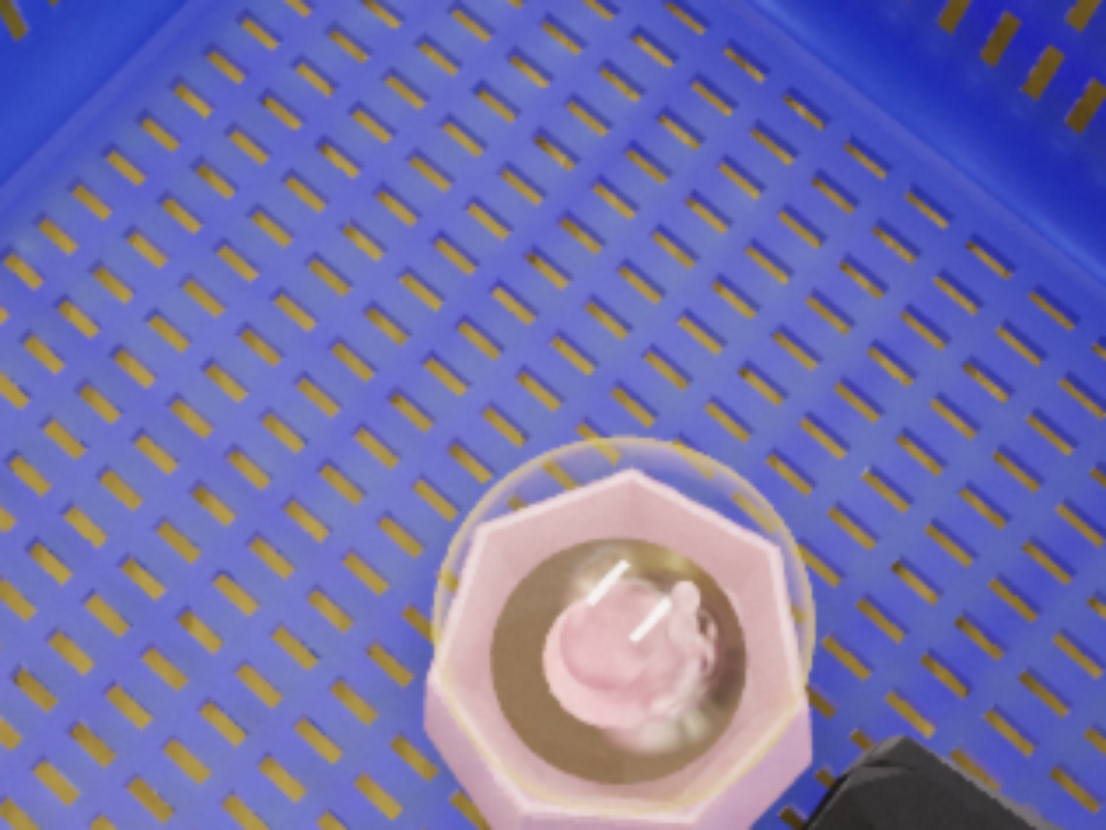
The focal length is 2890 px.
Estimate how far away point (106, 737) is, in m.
0.380
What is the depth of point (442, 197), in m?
0.397
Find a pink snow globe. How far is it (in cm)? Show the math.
Pixel: (621, 730)
Endpoints: (434, 641), (807, 674)
Size in the image = sqrt((807 - 434)^2 + (674 - 641)^2) = 374 px
Physical size ≈ 4.2 cm
Distance = focal length * physical size / size in the image = 2890 * 4.2 / 374 = 32.5 cm
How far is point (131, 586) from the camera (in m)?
0.385
